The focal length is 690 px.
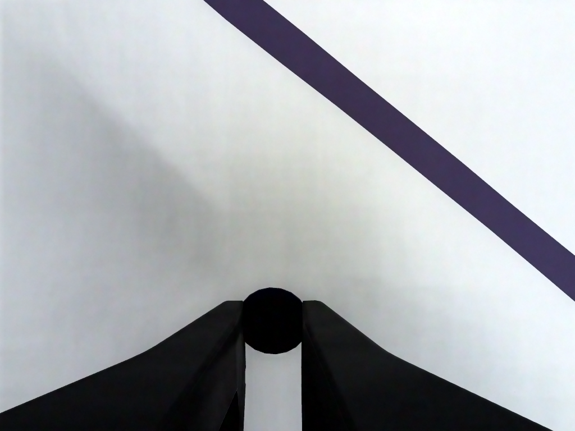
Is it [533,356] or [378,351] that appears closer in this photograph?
[378,351]

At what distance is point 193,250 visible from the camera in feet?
0.431

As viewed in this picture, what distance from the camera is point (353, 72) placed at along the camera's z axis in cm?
12.3

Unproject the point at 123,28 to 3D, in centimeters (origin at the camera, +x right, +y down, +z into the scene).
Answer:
(-2.9, -3.3, 12.2)

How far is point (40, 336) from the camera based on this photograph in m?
0.135

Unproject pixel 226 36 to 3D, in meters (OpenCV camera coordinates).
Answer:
(-0.011, -0.032, 0.122)

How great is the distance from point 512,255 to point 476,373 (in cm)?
2.5

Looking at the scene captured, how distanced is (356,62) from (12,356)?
3.43 inches

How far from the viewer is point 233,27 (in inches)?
4.81

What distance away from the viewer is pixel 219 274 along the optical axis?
13.3 cm

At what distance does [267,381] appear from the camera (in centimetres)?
13.8

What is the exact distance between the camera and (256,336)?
0.334 ft

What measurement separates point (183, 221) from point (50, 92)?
33mm

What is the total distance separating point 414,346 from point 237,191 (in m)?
0.047

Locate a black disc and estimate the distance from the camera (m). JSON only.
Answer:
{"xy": [277, 316], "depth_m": 0.100}

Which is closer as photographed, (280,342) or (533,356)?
(280,342)

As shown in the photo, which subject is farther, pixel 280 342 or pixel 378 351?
pixel 280 342

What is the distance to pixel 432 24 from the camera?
0.399ft
